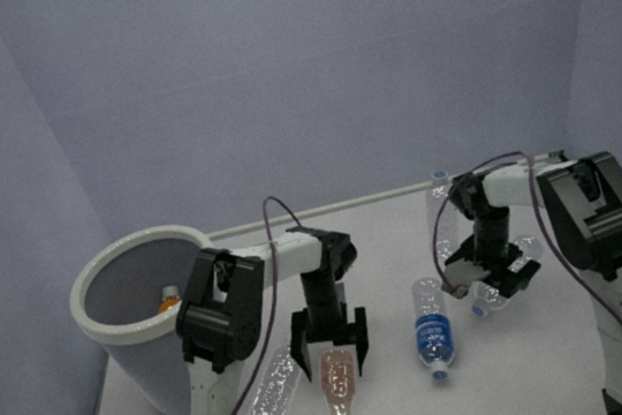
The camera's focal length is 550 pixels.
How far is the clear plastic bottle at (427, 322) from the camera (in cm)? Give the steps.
True span ≈ 6.4 cm
Edge pixels: (414, 324), (450, 319)
Apparent span = sqrt((450 - 414)^2 + (324 - 319)^2) = 36 px
Distance = focal length * true span / apparent span = 550 * 6.4 / 36 = 97.8 cm
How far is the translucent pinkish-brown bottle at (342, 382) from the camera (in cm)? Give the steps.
True span ≈ 6.1 cm
Edge pixels: (320, 382), (355, 382)
Apparent span = 355 - 320 = 35 px
Distance = focal length * true span / apparent span = 550 * 6.1 / 35 = 95.9 cm
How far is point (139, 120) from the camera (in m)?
1.245
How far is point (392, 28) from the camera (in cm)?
117.9
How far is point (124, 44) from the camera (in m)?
1.141
